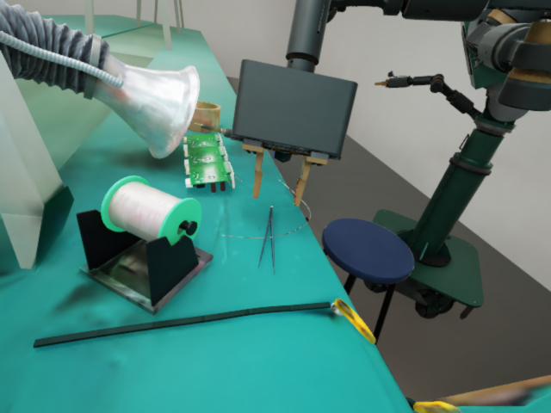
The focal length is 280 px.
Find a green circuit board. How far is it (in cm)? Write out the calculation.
Pixel: (210, 154)
Opposite edges: (184, 164), (230, 161)
Apparent span = sqrt((230 - 184)^2 + (164 - 161)^2) = 46 px
Actual span ≈ 7.8 cm
Distance = focal length * actual span / apparent span = 280 * 7.8 / 46 = 47.5 cm
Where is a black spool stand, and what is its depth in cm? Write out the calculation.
Pixel: (151, 277)
Opposite edges: (77, 221), (185, 285)
Apparent span = sqrt((185 - 77)^2 + (285 - 221)^2) = 126 px
Actual span ≈ 11.0 cm
Distance = focal length * actual span / apparent span = 280 * 11.0 / 126 = 24.4 cm
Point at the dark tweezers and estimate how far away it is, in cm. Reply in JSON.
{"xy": [271, 213], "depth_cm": 40.3}
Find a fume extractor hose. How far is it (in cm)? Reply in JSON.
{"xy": [39, 60], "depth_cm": 33.1}
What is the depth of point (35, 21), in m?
0.324
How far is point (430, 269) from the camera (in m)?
1.178
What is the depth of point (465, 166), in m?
1.036
